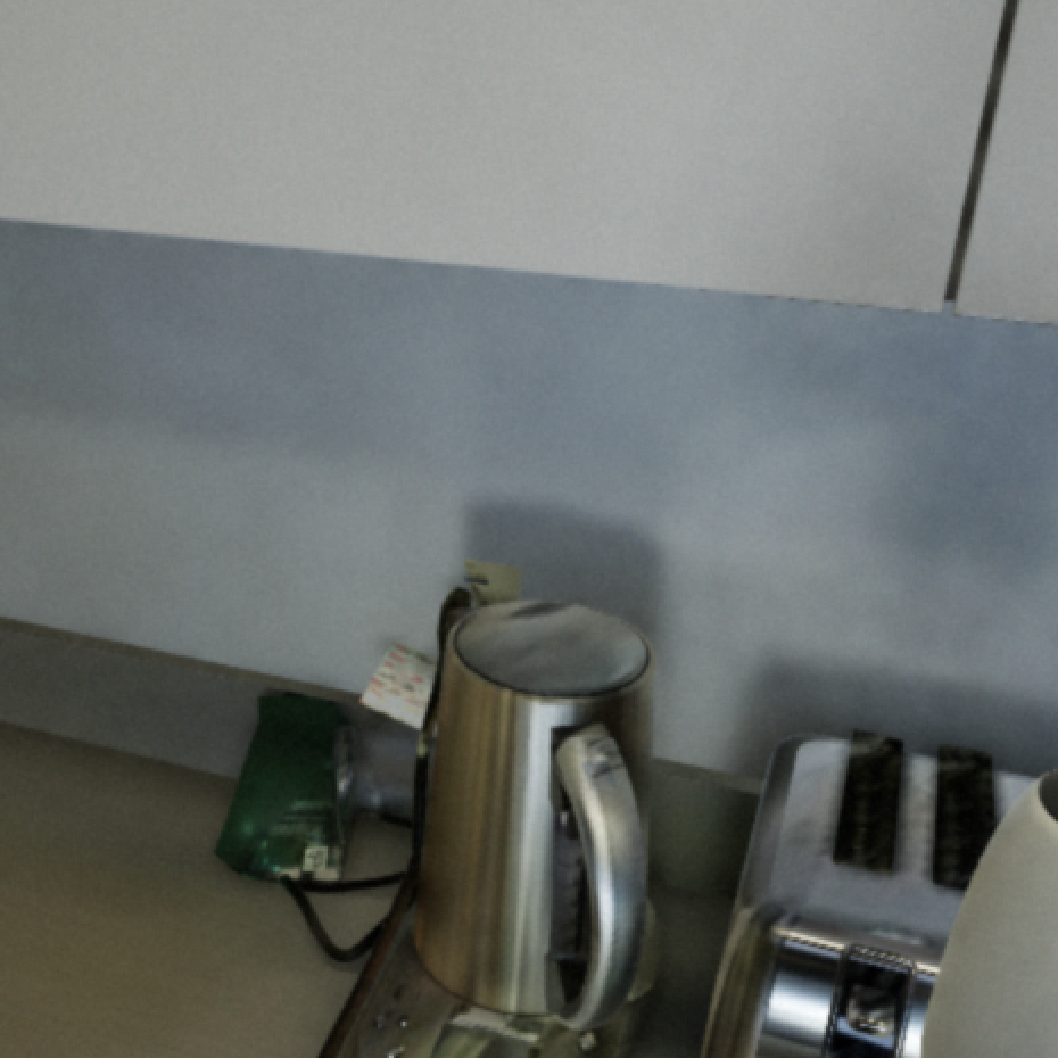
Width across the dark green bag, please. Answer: 3.8 inches
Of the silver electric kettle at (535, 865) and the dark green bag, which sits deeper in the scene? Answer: The dark green bag
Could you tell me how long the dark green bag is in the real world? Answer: 5.7 inches
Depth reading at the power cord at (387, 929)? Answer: 27.7 inches
